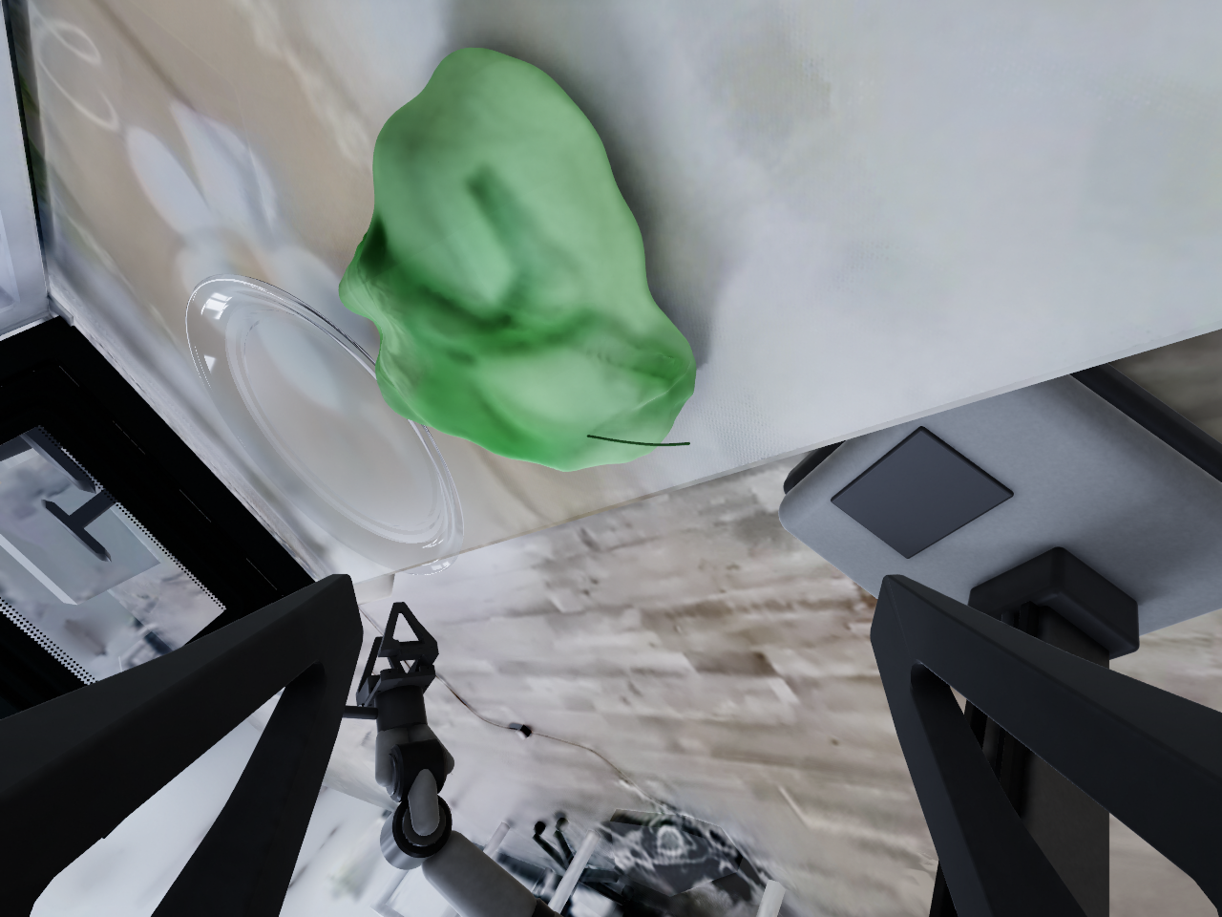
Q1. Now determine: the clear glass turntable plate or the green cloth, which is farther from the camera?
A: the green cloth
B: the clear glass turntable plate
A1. B: the clear glass turntable plate

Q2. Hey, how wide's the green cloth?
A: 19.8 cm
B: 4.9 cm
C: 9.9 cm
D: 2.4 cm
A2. C: 9.9 cm

